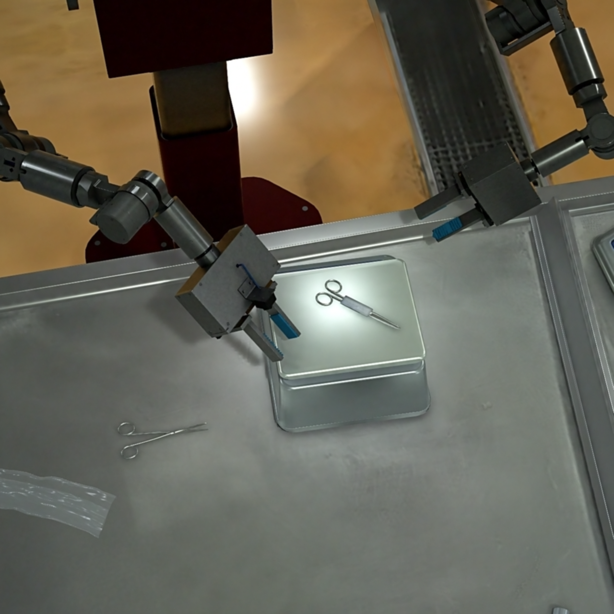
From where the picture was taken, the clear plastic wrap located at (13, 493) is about 1.9 meters away.
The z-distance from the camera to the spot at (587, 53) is 2.0 meters.
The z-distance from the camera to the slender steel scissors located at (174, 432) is 1.9 meters.
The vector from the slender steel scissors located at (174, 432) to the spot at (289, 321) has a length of 0.3 meters.
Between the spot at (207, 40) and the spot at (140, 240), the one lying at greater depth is the spot at (140, 240).
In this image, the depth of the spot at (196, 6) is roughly 1.9 meters.
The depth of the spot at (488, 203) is 2.0 meters.
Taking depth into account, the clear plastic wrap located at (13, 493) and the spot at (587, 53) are 1.1 meters apart.
